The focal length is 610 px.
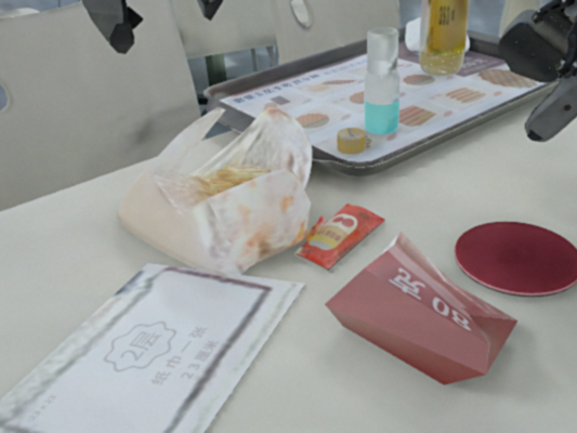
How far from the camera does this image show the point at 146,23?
85.9 cm

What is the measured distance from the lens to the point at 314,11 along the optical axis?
1.044 meters

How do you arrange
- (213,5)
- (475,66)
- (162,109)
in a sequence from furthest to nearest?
(162,109)
(475,66)
(213,5)

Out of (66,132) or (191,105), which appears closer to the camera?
(66,132)

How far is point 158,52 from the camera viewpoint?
2.877 ft

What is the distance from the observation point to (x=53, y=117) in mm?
821

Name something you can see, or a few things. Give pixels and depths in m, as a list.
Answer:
- food bag (234, 241): 0.442 m
- fry (237, 174): 0.524 m
- red round coaster (497, 248): 0.458 m
- red card box (449, 337): 0.336 m
- dark tray (279, 74): 0.807 m
- clear tea bottle (441, 53): 0.749 m

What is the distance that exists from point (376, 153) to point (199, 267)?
23.4 cm

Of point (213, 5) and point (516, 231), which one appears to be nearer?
point (213, 5)

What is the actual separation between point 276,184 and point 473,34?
0.563 m

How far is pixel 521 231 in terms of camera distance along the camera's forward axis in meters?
0.475

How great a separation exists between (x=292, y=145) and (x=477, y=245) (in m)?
0.180

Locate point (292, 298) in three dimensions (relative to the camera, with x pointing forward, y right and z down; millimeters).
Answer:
(428, 3, 58)

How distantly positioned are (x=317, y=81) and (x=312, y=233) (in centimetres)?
36.1

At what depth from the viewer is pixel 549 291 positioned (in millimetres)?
412

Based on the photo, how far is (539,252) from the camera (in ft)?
1.476

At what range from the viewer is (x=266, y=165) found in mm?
543

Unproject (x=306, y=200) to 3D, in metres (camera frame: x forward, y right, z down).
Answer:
(0.472, 0.014, -0.012)
